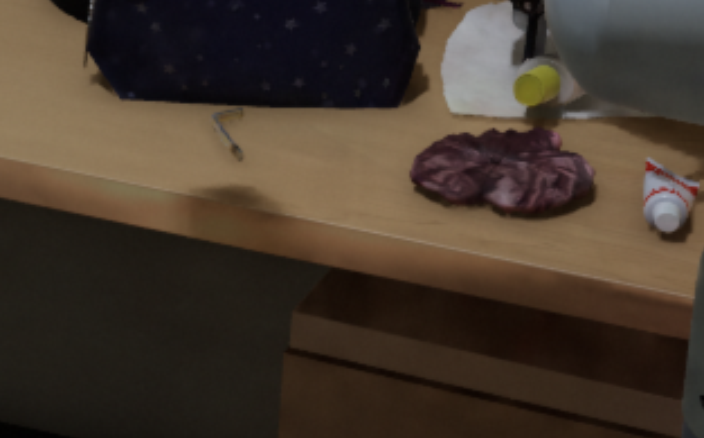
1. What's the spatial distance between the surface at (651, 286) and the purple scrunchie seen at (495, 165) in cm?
15 centimeters
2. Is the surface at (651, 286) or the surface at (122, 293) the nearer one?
the surface at (651, 286)
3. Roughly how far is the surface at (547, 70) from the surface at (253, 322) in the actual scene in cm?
89 centimeters
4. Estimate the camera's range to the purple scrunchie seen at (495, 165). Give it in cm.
196 centimeters
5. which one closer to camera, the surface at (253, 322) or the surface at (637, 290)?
the surface at (637, 290)
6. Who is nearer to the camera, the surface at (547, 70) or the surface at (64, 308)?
the surface at (547, 70)
